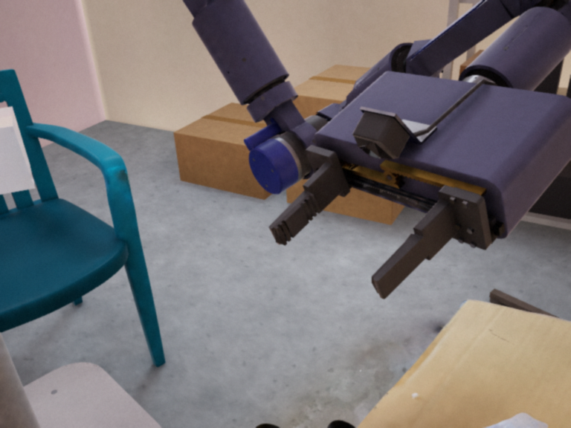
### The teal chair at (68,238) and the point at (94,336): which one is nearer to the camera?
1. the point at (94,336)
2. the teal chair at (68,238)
2.

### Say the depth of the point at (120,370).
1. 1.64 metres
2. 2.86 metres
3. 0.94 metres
1.

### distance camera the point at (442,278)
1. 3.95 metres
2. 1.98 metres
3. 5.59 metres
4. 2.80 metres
2.

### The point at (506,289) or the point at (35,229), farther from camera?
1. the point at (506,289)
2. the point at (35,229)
1.

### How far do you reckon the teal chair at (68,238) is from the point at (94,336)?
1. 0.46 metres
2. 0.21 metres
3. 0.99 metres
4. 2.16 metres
1.

